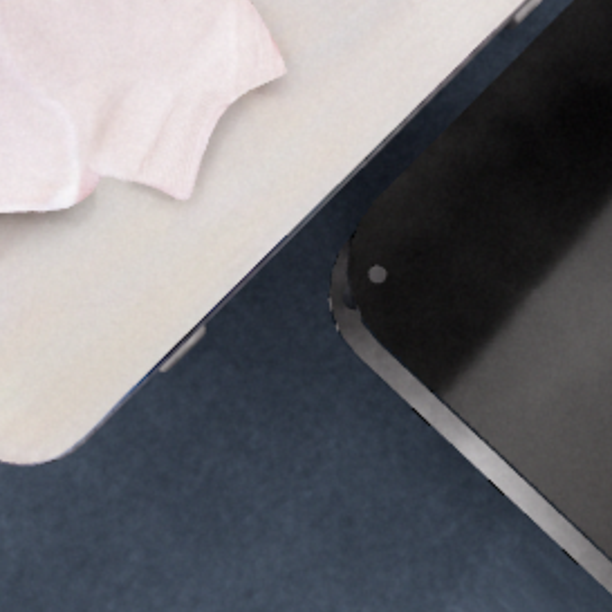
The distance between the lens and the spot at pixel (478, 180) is 62.8 cm.
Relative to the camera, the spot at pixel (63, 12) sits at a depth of 35.4 cm.
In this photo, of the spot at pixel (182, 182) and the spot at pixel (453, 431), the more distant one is the spot at pixel (453, 431).
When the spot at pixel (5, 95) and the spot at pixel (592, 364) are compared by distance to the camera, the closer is the spot at pixel (5, 95).
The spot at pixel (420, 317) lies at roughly 60.9 cm from the camera.
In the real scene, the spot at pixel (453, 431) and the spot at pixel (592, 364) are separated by 13.0 cm, point to point.
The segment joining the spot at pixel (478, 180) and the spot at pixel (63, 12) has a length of 34.7 cm.
